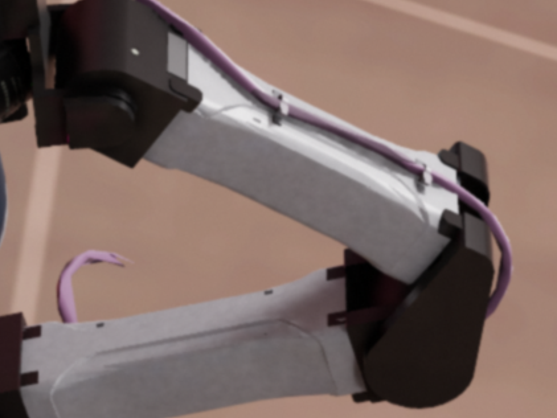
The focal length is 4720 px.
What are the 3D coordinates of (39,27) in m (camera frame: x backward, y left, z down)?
(-2.551, 0.129, -0.098)

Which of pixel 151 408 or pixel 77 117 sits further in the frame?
pixel 151 408

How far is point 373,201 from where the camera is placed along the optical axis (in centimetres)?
263.0

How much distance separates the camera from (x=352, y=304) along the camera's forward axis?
2.722 metres

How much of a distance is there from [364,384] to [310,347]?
41 mm

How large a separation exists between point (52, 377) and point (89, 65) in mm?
237

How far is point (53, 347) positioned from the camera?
273.4cm

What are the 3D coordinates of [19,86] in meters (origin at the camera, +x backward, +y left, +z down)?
(-2.587, 0.142, -0.067)

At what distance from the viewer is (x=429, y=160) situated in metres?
2.665

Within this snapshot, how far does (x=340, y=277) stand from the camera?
271.5 cm

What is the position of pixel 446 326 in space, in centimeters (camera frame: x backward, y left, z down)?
(-266.2, -9.4, 6.6)

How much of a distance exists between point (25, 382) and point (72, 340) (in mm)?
39

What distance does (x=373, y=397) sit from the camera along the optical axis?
271.5 centimetres

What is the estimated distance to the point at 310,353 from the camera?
2.696 metres

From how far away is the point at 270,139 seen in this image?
260.2 cm

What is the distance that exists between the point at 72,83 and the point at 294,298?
0.750ft

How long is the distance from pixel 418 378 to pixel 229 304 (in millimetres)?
121

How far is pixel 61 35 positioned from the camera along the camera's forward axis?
259.8cm

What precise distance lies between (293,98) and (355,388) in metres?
0.185
